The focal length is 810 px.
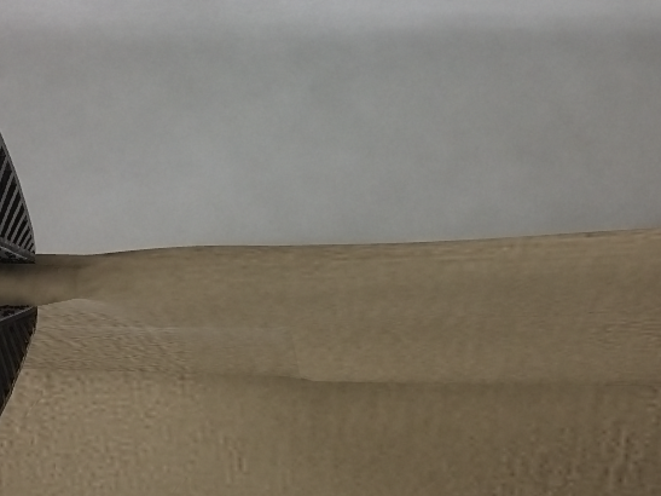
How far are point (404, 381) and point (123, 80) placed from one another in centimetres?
13.8

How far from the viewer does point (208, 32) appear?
26.7cm

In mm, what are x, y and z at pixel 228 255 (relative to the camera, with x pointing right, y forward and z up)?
(-26, 208, -2)

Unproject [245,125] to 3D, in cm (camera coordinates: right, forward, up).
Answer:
(-2.8, 27.1, 4.1)

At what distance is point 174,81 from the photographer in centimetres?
27.1

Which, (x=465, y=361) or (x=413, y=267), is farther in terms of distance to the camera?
(x=465, y=361)

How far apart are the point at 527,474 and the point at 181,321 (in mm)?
130

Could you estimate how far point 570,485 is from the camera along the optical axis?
0.277 meters

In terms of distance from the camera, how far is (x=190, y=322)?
0.775 ft

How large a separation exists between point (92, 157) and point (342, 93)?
8.9 centimetres

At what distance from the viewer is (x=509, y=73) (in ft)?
0.859

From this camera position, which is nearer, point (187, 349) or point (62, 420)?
point (187, 349)

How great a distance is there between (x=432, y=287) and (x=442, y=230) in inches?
2.19

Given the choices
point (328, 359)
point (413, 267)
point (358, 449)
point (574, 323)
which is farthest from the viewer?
point (358, 449)

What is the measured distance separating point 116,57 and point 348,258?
0.392 ft

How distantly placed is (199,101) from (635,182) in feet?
0.476

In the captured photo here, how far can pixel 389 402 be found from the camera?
0.276m

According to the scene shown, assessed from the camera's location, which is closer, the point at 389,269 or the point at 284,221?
the point at 389,269

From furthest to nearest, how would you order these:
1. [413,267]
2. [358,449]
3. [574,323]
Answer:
[358,449] > [574,323] > [413,267]

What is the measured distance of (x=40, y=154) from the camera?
278 millimetres

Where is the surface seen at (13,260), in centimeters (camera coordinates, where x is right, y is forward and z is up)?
(-7.6, 19.3, -0.3)

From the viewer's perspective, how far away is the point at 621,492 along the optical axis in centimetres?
27.6

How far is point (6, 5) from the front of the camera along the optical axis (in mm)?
271
